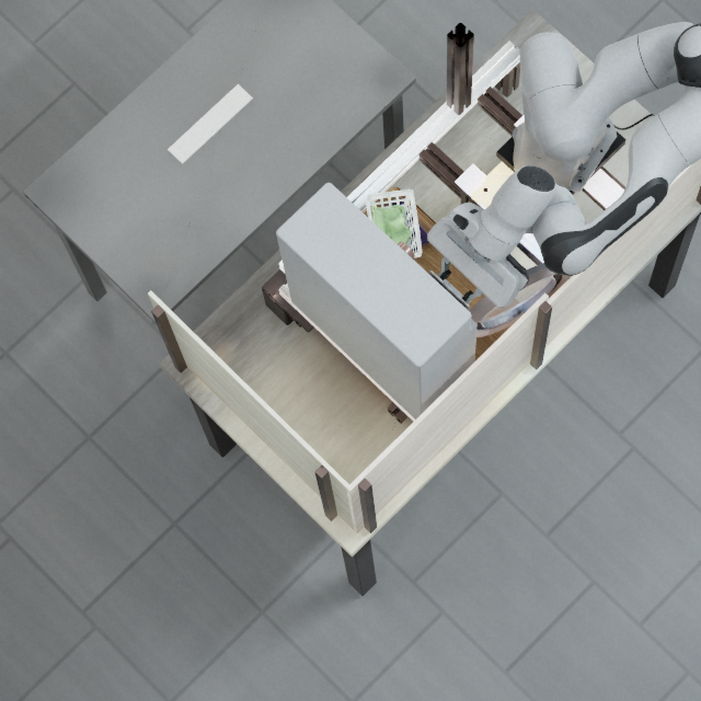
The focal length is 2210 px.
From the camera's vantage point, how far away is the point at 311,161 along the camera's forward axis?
15.756 feet

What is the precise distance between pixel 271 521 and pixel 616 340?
3.138 feet

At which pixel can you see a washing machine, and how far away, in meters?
(408, 324), 4.059 meters

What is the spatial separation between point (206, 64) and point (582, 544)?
1464 mm

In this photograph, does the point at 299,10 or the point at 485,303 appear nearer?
the point at 485,303

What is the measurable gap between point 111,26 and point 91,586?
1.458 metres

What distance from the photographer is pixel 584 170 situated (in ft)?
14.737

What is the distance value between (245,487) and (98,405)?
0.422 m

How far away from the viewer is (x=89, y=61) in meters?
5.686

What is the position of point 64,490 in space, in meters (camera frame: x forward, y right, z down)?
(5.380, -0.697, 0.340)

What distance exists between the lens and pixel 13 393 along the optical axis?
545.1 centimetres

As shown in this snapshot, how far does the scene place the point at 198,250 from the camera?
15.605 ft

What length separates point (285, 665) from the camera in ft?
17.205

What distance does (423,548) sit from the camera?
5309mm

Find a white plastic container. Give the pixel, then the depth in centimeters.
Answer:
[400,193], 456.7 centimeters

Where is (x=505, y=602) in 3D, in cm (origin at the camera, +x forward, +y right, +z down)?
(526.5, 36.9, 60.1)

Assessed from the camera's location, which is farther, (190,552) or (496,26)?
(496,26)

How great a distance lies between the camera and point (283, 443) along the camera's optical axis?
14.455 feet
